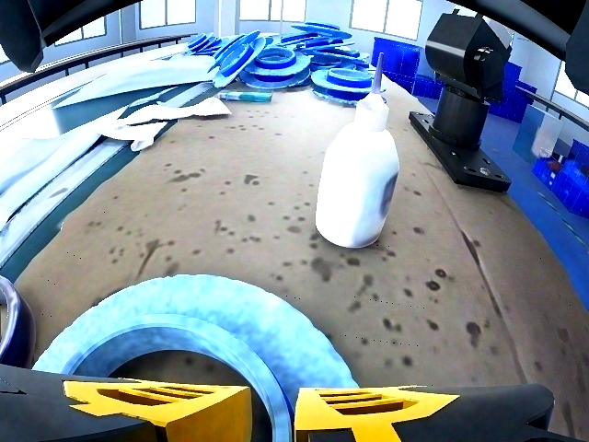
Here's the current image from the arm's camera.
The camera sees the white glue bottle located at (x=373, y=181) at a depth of 14.1 cm.
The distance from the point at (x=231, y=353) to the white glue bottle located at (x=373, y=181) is 10.3 cm.
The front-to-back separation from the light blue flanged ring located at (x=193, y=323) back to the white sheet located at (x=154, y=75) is 51.3 cm.
